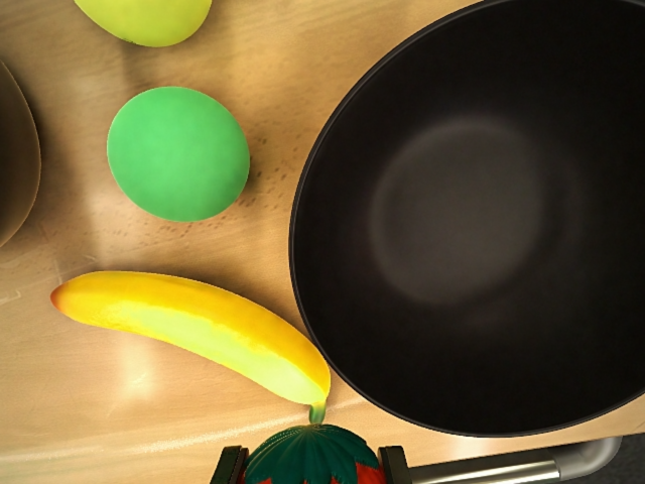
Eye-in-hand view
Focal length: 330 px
1. Please estimate how far the yellow banana at [285, 351] lies from the spot at pixel [609, 334]. I need it in cm. No need to be exact. Say it as you would aloud.
sixteen centimetres
2. Tell me how far into the scene the spot at pixel [242, 91] sits, measured from the camera. I need it in cm. No need to be exact. Say it as you would aloud.
seventeen centimetres
3. how much behind the green ball at [171, 167] is the spot at pixel [609, 334]
I need it in cm. No need to be exact. Say it as you would aloud.
three centimetres
4. I'd like the distance from the camera to the yellow banana at [285, 351]. I need it in cm. No need to be exact. Say it as you would aloud.
eighteen centimetres
5. checking depth order, the spot at pixel [545, 21] or the spot at pixel [177, 314] nearer the camera?
the spot at pixel [545, 21]
6. Where along the depth axis is the spot at pixel [125, 95], counting from the camera? I need it in cm. No need to be exact. Say it as you would aloud.
eighteen centimetres
7. Estimate depth: the spot at pixel [463, 246]. I need it in cm. No need to be exact. Say it as you would aloud.
nineteen centimetres
8. depth from camera for the spot at pixel [478, 470]
I need it in cm. No need to be exact. Say it as you would aloud.
twenty-six centimetres
